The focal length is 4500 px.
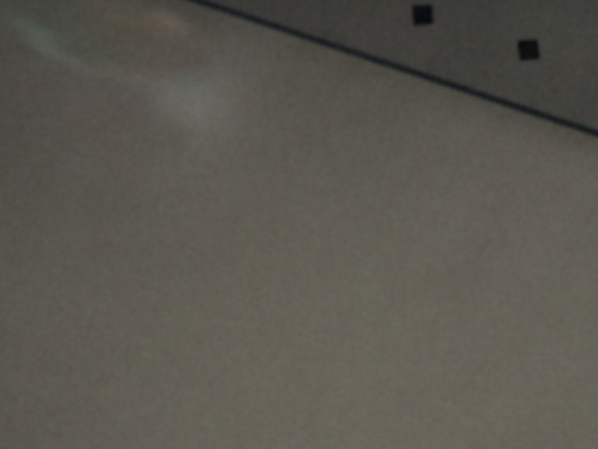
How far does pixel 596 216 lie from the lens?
102.1cm

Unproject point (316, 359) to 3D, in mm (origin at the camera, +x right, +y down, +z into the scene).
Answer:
(4, 30, 1016)

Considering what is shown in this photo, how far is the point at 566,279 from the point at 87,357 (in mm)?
110

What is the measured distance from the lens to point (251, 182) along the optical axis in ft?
3.343

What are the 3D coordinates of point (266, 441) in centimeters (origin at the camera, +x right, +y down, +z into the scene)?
(-0.7, 4.9, 101.4)

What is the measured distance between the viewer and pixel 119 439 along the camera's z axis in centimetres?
101.3

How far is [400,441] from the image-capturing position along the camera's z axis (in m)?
1.015

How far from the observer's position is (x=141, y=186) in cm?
101.8

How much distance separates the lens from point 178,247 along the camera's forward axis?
1.017 m

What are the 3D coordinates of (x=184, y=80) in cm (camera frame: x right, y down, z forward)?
(-2.6, -3.3, 102.1)

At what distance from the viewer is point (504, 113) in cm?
102.2

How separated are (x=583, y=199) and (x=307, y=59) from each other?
2.77 inches

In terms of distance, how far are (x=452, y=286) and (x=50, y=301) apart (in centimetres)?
9.1

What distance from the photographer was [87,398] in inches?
39.89

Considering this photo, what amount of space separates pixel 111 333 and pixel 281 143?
58 mm

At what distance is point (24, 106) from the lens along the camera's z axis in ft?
3.343
